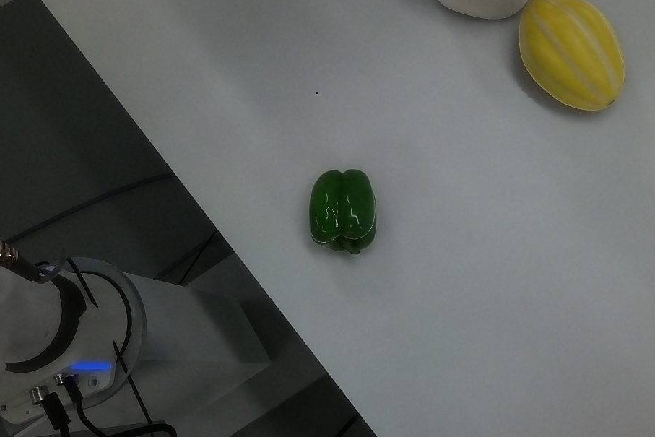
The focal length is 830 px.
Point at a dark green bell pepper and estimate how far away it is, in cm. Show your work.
Location: (344, 198)
Edges: (343, 172), (343, 251)
Size in pixels = 251 - 172 = 79 px
True size ≈ 8.7 cm
Distance from the camera = focal length × true size / size in pixels = 830 × 8.7 / 79 = 91.4 cm
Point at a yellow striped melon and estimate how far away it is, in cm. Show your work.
Location: (586, 55)
Edges: (519, 51), (621, 51)
Size in pixels = 621 - 519 = 102 px
True size ≈ 10.5 cm
Distance from the camera = focal length × true size / size in pixels = 830 × 10.5 / 102 = 85.4 cm
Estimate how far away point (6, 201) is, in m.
1.922
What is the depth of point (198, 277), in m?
1.762
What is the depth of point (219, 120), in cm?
101.5
